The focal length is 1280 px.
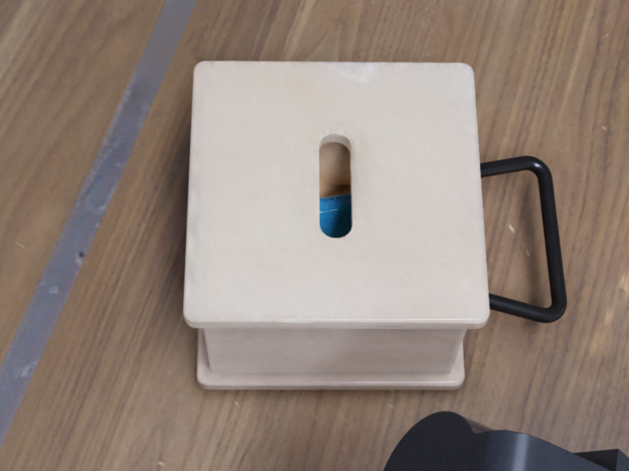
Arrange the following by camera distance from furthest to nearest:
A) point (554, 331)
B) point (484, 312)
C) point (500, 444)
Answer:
point (554, 331), point (484, 312), point (500, 444)

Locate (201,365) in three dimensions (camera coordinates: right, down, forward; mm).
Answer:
(-63, 72, 718)

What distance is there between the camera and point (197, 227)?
642 mm

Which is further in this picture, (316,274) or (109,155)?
(109,155)

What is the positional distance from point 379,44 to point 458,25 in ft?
0.176

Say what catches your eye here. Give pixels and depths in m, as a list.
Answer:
- drawer [540,169]: 0.731 m
- wooden box [420,235]: 0.642 m

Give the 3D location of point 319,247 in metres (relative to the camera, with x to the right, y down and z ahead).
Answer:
(0.002, 0.006, 0.639)

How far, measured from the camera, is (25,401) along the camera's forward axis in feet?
2.357

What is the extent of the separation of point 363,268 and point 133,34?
0.277 metres

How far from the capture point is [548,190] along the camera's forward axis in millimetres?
725

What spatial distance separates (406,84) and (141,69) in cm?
20.8

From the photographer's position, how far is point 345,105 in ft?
2.210

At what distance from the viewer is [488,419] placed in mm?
719

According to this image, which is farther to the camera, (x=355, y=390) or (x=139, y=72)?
(x=139, y=72)

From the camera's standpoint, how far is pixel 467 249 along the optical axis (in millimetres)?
640

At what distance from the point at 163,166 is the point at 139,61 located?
0.254 ft

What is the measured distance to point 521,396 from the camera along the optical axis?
2.378 feet

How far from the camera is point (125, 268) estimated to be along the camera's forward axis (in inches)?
29.69
